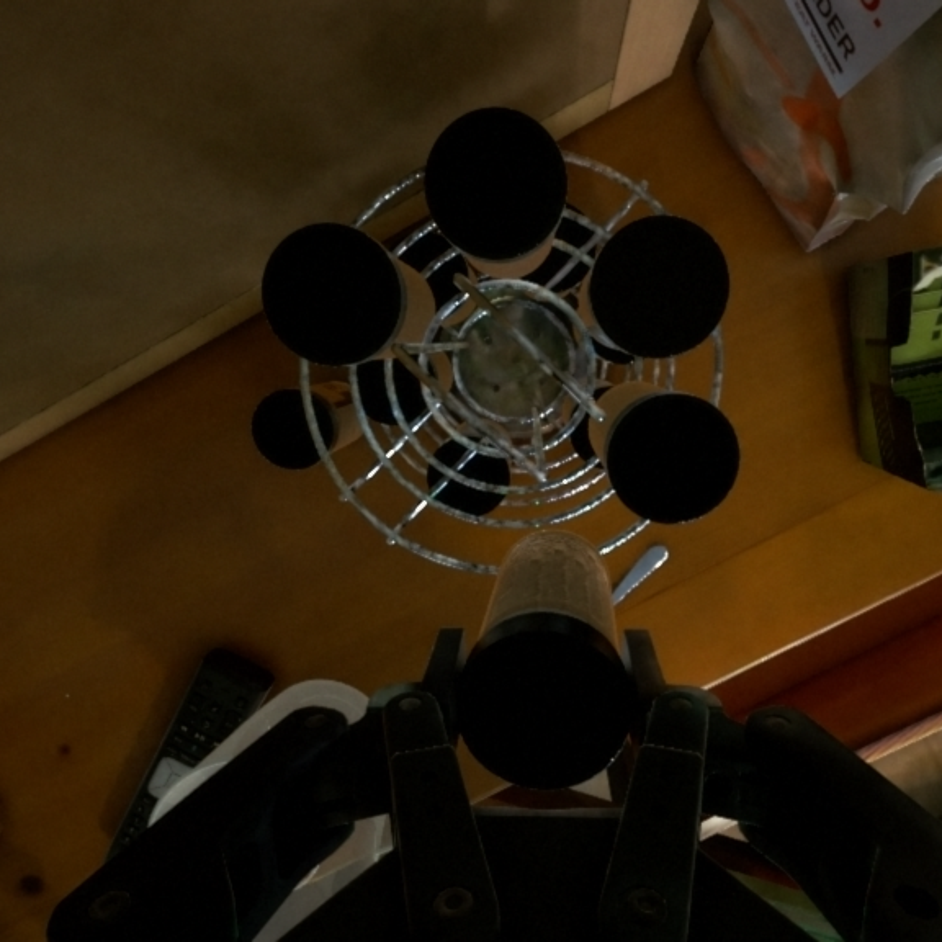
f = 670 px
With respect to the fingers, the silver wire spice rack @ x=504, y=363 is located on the left.
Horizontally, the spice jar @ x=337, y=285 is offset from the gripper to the left.
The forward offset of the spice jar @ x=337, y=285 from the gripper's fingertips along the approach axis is 47mm.
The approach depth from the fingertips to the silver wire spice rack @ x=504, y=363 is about 270mm.
